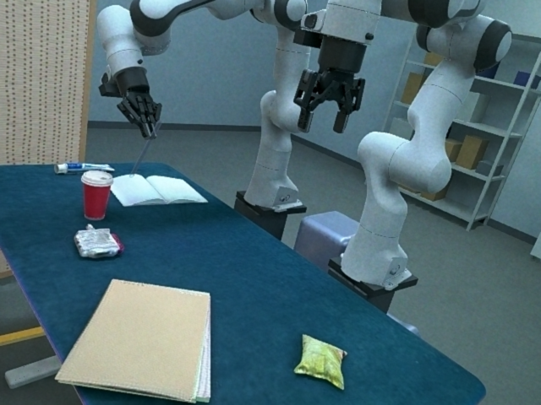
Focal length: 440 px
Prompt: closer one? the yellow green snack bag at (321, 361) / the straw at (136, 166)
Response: yellow green snack bag

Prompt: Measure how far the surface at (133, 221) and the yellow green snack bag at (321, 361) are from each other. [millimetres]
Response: 691

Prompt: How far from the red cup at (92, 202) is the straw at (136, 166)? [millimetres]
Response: 160

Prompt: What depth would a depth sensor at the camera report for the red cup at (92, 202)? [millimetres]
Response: 1194

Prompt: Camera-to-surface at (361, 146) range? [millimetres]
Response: 1178

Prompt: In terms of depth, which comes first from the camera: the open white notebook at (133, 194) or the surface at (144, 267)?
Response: surface at (144, 267)

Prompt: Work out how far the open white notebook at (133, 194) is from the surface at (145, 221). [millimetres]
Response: 167

